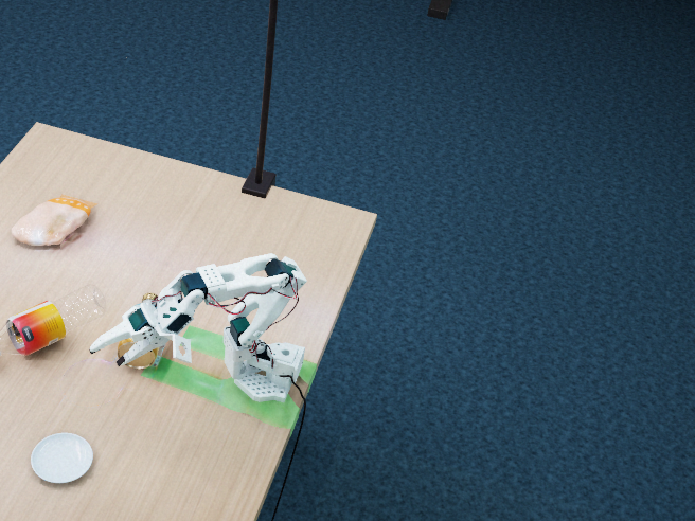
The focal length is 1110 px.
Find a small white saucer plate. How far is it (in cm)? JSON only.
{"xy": [50, 457], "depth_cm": 164.3}
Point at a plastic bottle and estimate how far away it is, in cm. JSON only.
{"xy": [14, 340], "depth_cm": 175.0}
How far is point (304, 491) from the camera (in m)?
2.478
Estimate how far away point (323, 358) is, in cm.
278.2
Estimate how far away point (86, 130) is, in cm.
340.0
